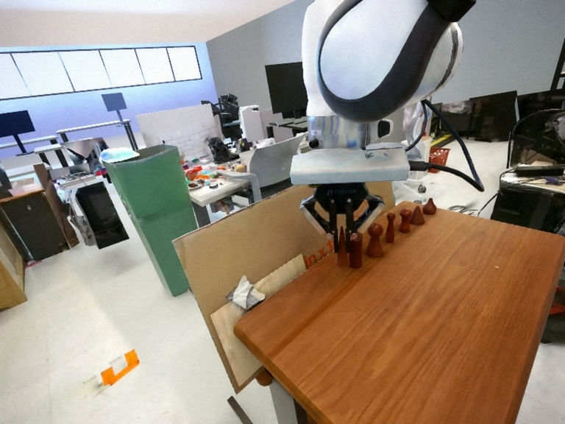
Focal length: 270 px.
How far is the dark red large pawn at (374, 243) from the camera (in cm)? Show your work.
Physical size ≈ 7.7 cm
Edge pixels: (374, 222), (374, 258)
Apparent size = 258 - 222 = 36 px
Depth = focal length * physical size / apparent size = 270 * 7.7 / 36 = 57.8 cm
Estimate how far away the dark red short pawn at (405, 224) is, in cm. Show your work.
Physical size ≈ 6.0 cm
Edge pixels: (405, 233), (406, 208)
Apparent size = sqrt((406 - 405)^2 + (233 - 208)^2) = 25 px
Depth = focal length * physical size / apparent size = 270 * 6.0 / 25 = 64.8 cm
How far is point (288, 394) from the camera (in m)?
0.467
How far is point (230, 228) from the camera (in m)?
0.459
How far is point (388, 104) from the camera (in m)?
0.221
